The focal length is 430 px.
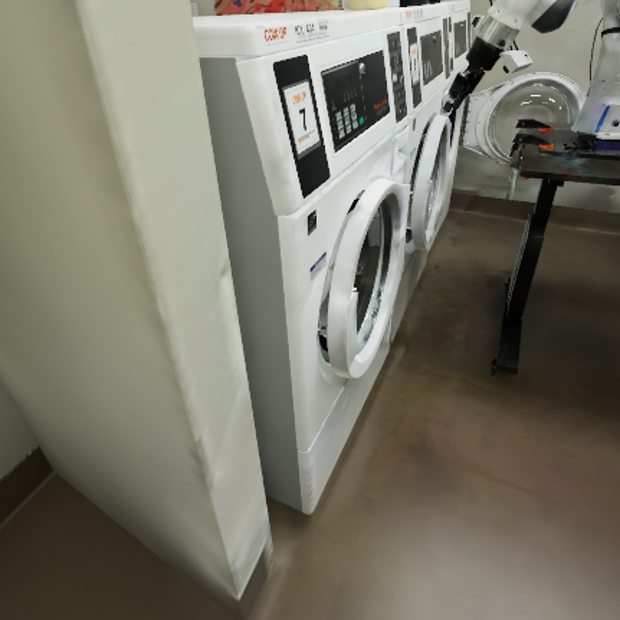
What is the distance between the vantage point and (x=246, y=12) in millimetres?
1151

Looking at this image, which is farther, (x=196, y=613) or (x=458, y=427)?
(x=458, y=427)

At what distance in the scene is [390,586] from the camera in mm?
1053

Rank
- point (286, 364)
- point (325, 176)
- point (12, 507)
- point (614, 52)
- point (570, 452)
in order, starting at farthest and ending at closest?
point (570, 452)
point (12, 507)
point (614, 52)
point (286, 364)
point (325, 176)

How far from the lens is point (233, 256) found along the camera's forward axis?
2.414 feet

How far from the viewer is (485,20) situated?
0.953m

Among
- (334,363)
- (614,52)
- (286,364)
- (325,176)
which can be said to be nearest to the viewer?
(325,176)

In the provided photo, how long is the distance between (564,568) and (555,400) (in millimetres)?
560

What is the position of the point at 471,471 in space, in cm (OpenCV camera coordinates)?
(46.7, 46.3, 128.2)

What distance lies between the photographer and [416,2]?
52.78 inches

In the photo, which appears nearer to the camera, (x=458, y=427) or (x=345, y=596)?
(x=345, y=596)

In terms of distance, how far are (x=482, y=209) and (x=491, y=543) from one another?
2.057 meters

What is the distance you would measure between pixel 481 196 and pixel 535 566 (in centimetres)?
209.3

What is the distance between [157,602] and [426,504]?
71.0 cm

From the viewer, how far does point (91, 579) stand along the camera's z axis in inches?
42.60

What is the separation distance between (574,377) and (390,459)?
0.774 m

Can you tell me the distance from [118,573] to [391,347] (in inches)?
44.48

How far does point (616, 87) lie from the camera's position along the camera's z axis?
1134 millimetres

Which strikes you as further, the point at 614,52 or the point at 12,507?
the point at 12,507

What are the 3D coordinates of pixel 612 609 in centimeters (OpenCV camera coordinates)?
(67.1, 66.1, 100.6)

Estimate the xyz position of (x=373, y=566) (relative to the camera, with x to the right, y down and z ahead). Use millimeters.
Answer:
(154, 620, 1089)

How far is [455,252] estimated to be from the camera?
7.592 ft

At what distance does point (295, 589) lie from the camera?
1054 millimetres
